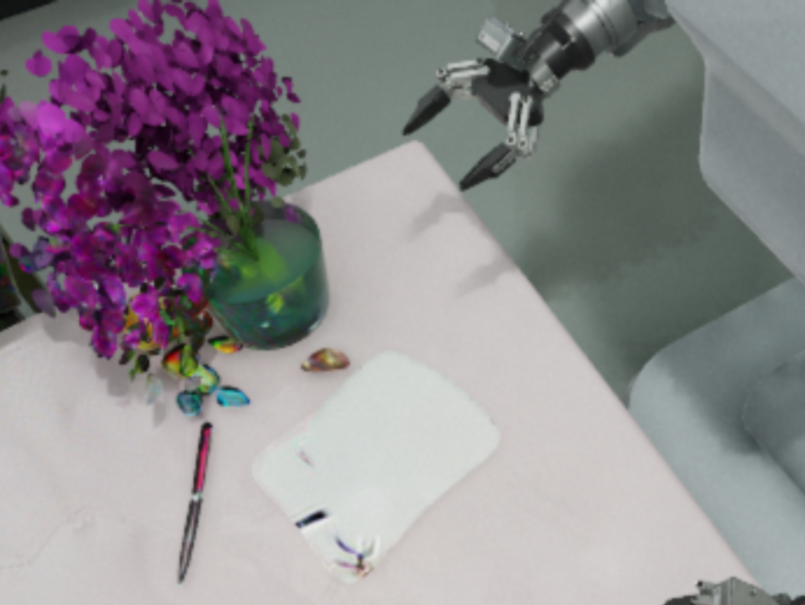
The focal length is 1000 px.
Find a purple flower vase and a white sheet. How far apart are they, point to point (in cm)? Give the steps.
Purple flower vase: at (250, 276), depth: about 120.7 cm
White sheet: at (339, 466), depth: about 113.4 cm
Offset in the image plane: about 25.3 cm
Depth offset = 120.7 - 113.4 = 7.3 cm
Straight-line distance = sqrt(offset in the image plane^2 + depth offset^2) = sqrt(25.3^2 + 7.3^2) = 26.3 cm
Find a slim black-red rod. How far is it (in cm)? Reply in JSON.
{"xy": [204, 449], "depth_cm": 115.4}
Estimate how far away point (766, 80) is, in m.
0.718
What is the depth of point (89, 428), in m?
1.187
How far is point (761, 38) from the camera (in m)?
0.700
